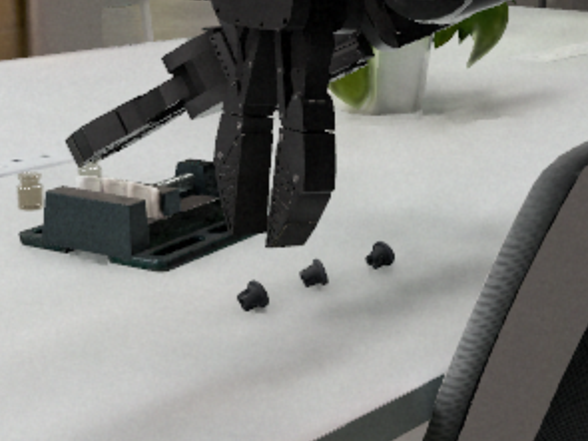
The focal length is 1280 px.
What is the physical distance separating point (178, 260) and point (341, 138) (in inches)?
19.53

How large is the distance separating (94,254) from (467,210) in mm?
322

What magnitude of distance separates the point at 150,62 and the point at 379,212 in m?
0.927

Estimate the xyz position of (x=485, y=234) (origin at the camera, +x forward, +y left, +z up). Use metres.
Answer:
(0.995, -0.147, -0.011)

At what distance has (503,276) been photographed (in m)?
0.656

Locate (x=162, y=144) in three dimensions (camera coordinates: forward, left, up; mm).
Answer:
(1318, 135, 78)

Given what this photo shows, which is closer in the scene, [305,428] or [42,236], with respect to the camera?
[305,428]

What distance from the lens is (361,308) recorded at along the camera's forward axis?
2.681 ft

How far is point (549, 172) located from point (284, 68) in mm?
200

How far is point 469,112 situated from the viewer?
1.523 metres

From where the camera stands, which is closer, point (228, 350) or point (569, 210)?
point (569, 210)

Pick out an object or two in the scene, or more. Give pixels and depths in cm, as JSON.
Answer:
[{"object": "bench vise", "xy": [194, 226], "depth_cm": 95.6}]

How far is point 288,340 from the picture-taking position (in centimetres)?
75.7

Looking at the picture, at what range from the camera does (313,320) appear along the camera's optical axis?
0.793m

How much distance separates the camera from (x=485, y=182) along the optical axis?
46.00 inches

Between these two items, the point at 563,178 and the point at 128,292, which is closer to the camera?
the point at 563,178

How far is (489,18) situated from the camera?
58.56 inches

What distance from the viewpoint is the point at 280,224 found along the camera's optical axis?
0.773 meters
